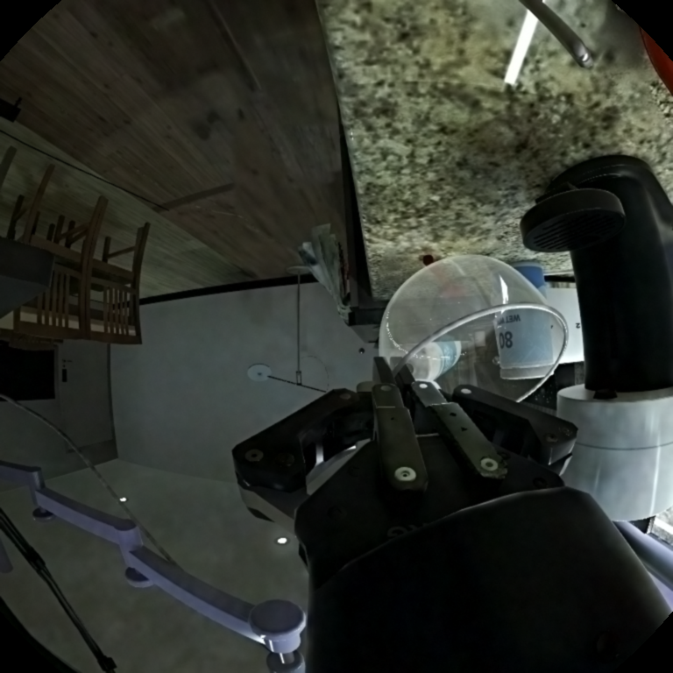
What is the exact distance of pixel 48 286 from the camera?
0.107 meters

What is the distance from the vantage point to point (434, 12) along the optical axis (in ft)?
0.248

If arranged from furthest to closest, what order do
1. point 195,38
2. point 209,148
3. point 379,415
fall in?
point 209,148
point 195,38
point 379,415

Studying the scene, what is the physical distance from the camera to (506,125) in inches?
5.96

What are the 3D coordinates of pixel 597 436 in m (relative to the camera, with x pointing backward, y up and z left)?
(-0.151, -0.073, -0.191)

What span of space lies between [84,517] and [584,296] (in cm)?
56.3

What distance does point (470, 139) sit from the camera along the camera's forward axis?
174mm

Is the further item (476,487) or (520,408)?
(520,408)

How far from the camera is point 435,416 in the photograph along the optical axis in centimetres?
9.8

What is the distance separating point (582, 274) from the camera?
0.204 metres

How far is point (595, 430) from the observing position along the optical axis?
0.154m

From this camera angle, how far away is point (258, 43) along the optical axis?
2.049ft

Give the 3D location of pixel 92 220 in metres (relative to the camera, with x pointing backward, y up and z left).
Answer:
(-1.260, 0.686, 1.442)

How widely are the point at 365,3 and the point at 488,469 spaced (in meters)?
0.190

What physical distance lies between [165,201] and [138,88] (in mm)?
930

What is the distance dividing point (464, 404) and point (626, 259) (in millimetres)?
207

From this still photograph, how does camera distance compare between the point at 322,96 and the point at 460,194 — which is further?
the point at 322,96

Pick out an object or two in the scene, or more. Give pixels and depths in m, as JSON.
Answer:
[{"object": "black slotted disc", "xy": [580, 224], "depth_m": 0.149}]
